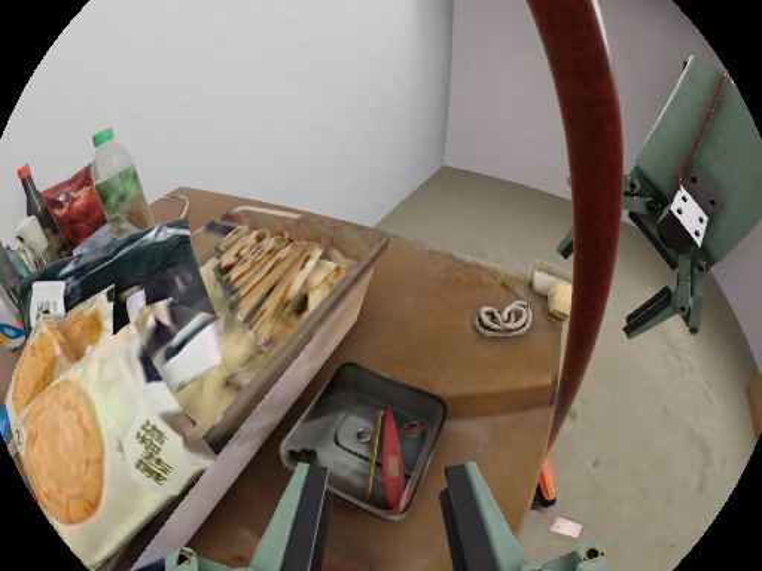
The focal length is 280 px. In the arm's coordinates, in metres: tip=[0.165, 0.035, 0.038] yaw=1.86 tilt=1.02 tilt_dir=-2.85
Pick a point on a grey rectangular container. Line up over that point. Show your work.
Grey rectangular container: pixel (319, 428)
Where the gripper would land: (384, 497)
Gap right in the picture ≈ -0.045 m
Gap up in the picture ≈ 0.046 m
Picture right, in the arm's axes = (cos(yaw), sin(yaw)) = (cos(1.86), sin(1.86)) = (-0.285, 0.958)
Picture up, in the arm's axes = (-sin(yaw), cos(yaw)) = (-0.958, -0.285)
Move = gap right × picture right + gap up × picture up = -0.045 × (-0.285, 0.958) + 0.046 × (-0.958, -0.285) = (-0.031, -0.056) m
New position = tip + move = (0.165, 0.035) + (-0.031, -0.056) = (0.134, -0.021) m
Distance to move = √((-0.031)² + (-0.056)²) = 0.064 m
Lined up before the move (within 0.02 m)? 0.064 ≥ 0.02, so no
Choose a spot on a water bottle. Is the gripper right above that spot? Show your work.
Water bottle: pixel (131, 217)
Where the gripper would land: (384, 497)
Gap right in the picture ≈ -0.318 m
Gap up in the picture ≈ 0.226 m
Picture right, in the arm's axes = (cos(yaw), sin(yaw)) = (cos(1.86), sin(1.86)) = (-0.285, 0.958)
Picture up, in the arm's axes = (-sin(yaw), cos(yaw)) = (-0.958, -0.285)
Move = gap right × picture right + gap up × picture up = -0.318 × (-0.285, 0.958) + 0.226 × (-0.958, -0.285) = (-0.126, -0.369) m
New position = tip + move = (0.165, 0.035) + (-0.126, -0.369) = (0.039, -0.334) m
Distance to move = √((-0.126)² + (-0.369)²) = 0.390 m
Lined up (within 0.02 m)? 0.390 ≥ 0.02, so no
